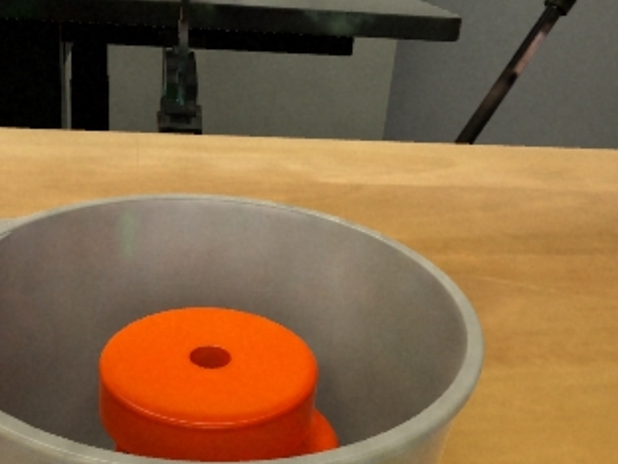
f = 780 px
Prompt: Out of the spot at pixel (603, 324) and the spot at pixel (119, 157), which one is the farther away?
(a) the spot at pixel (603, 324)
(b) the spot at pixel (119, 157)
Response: (b) the spot at pixel (119, 157)

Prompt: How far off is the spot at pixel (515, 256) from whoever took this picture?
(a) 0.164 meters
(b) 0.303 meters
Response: (b) 0.303 meters

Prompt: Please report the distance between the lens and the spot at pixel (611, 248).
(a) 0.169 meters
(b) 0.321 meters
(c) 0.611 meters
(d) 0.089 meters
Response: (b) 0.321 meters

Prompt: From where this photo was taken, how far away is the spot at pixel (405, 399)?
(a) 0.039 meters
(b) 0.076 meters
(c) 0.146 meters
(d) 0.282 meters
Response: (c) 0.146 meters

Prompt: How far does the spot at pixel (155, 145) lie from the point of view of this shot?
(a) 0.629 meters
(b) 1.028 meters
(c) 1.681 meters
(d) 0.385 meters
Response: (d) 0.385 meters

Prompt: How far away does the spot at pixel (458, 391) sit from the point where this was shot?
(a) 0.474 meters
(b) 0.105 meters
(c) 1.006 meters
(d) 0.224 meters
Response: (b) 0.105 meters

